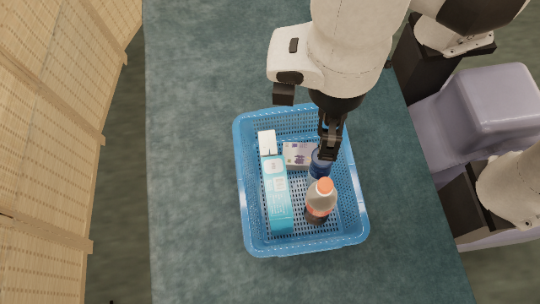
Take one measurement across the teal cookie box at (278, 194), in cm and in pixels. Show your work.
True span ≈ 5.0 cm
Endpoints: (265, 196), (290, 193)
Apparent span = √((290 - 265)² + (196 - 193)²) = 25 px
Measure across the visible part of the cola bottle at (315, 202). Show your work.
True span ≈ 5.7 cm
Endpoints: (305, 200), (333, 208)
Apparent span = √((333 - 305)² + (208 - 200)²) = 29 px
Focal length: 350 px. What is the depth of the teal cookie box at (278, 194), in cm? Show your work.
Distance = focal length · true span / apparent span = 350 · 5.0 / 25 = 70.0 cm
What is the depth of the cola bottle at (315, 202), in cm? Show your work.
Distance = focal length · true span / apparent span = 350 · 5.7 / 29 = 68.8 cm
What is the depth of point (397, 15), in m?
0.29
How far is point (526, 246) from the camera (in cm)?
149.5
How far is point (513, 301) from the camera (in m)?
1.41
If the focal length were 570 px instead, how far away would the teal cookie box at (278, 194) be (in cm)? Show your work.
Distance = focal length · true span / apparent span = 570 · 5.0 / 25 = 114.0 cm
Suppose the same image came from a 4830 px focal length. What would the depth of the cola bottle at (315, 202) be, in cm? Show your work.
Distance = focal length · true span / apparent span = 4830 · 5.7 / 29 = 949.3 cm
